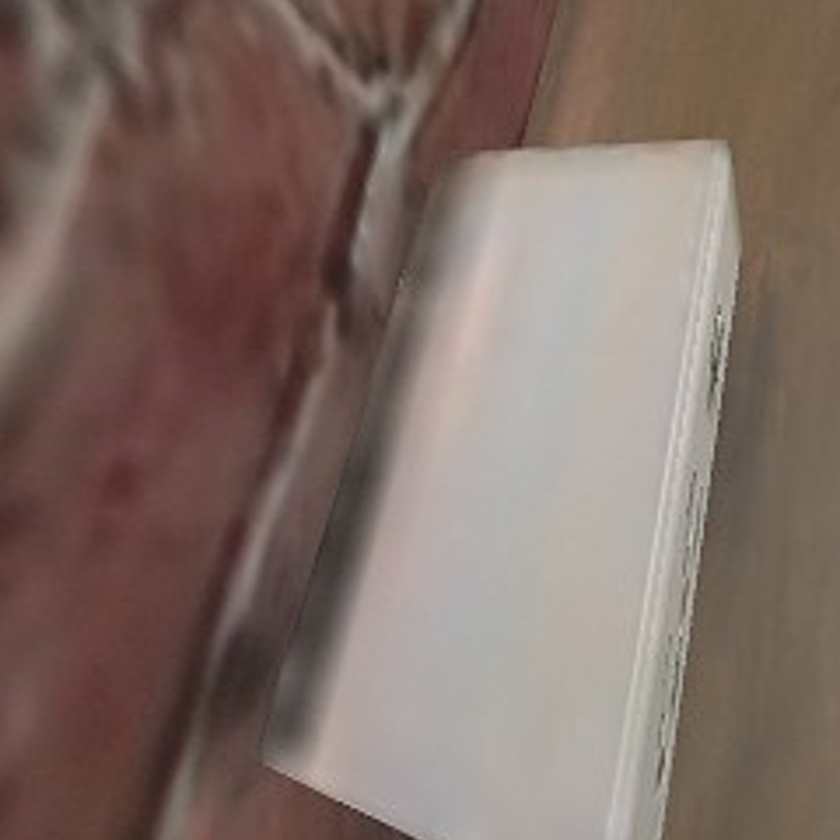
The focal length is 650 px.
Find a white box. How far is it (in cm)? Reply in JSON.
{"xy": [582, 477], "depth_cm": 11.9}
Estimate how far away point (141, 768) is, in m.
0.103
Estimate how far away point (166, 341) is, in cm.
10.2
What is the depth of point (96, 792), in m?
0.096
